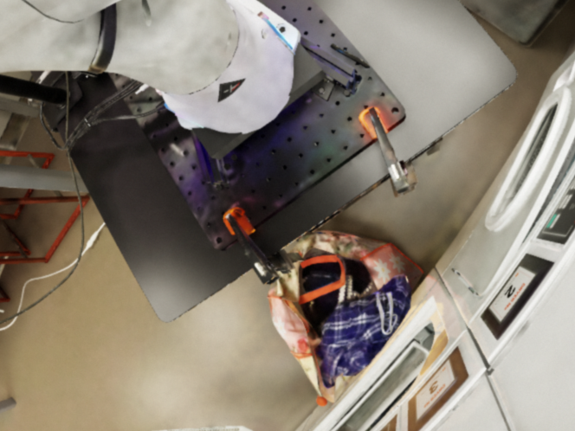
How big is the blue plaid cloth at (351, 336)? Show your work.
Real size ≈ 39.7 cm
Edge pixels: (320, 373), (405, 274)
Size in the image = √((405 - 320)² + (373 - 274)²) = 130 px
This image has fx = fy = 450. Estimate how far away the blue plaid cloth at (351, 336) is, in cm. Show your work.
Depth = focal length · real size / size in the image = 450 · 39.7 / 130 = 137.4 cm
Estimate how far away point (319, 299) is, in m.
1.38
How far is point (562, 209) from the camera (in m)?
0.53
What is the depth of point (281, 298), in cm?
133.1
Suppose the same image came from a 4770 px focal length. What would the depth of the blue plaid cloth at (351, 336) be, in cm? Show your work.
Depth = focal length · real size / size in the image = 4770 · 39.7 / 130 = 1456.7 cm
